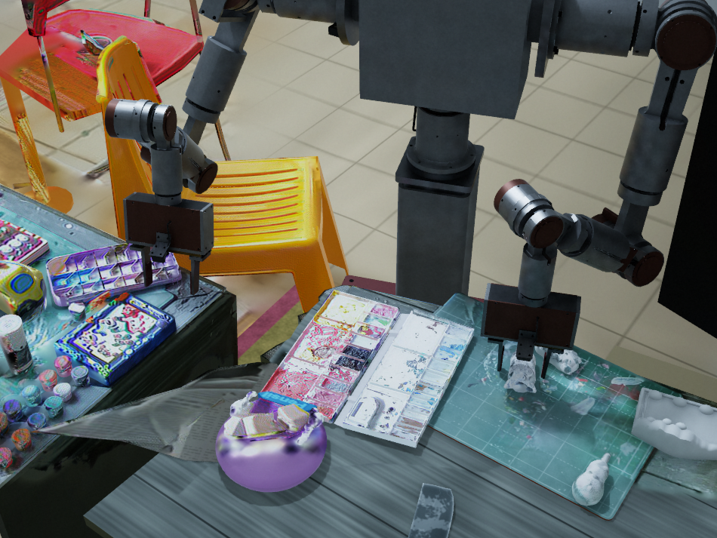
How much larger is the depth of the blue rectangular box located at (114, 352) than that of the white plaster tray located at (659, 412)? Use m.
about 0.3 m
Which is closer: pixel (114, 290), the whitish plaster figurine located at (524, 378)?
the whitish plaster figurine located at (524, 378)
Is the yellow rounded block located at (6, 285) further away from the camera than pixel (611, 232)?
yes
The white plaster figurine located at (585, 489) — depth? Use m.
about 1.4 m
What depth would a depth sensor at the camera report for the folding paint palette located at (346, 352)? Use m.
about 1.6 m
Of pixel (595, 237) and pixel (50, 253), which one is farther from the camera?
pixel (50, 253)
checking depth order, pixel (429, 517) or pixel (358, 364) nearer the camera?
pixel (429, 517)
